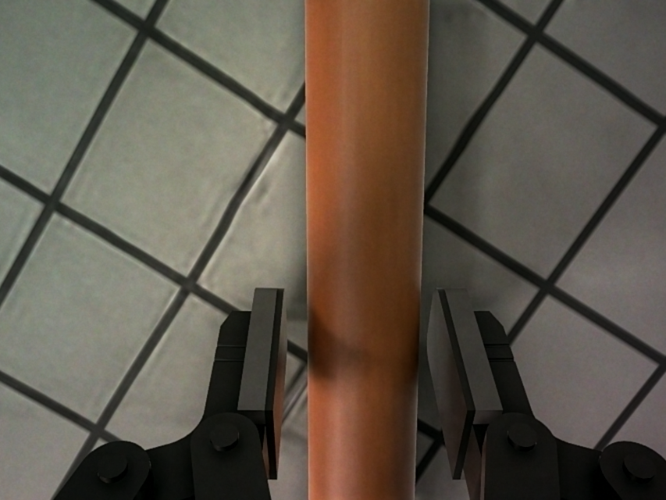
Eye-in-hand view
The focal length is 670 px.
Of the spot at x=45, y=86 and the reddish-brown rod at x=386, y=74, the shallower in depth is the reddish-brown rod at x=386, y=74.
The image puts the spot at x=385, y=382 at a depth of 15 centimetres.
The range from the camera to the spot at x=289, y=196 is 16 centimetres.
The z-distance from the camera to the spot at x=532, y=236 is 17 centimetres.
